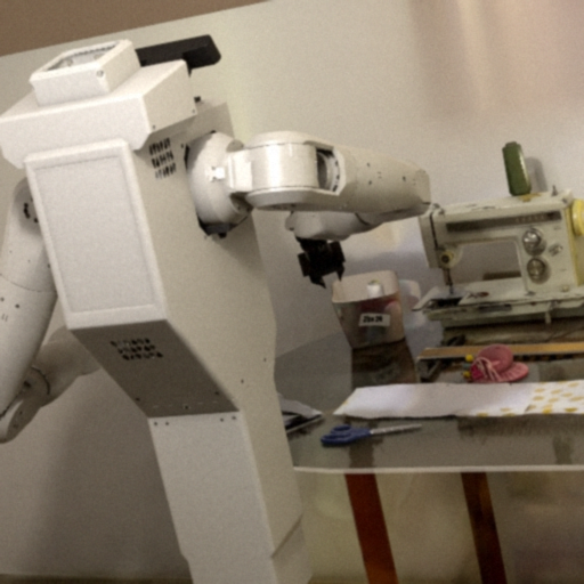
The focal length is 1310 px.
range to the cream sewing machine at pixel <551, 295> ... 282 centimeters
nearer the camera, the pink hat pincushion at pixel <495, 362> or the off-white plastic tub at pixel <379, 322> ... The pink hat pincushion
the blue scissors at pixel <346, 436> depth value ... 246 centimeters
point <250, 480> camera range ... 221 centimeters
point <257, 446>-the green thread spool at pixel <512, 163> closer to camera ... Point <257, 446>
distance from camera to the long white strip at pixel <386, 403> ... 257 centimeters
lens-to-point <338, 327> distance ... 339 centimeters
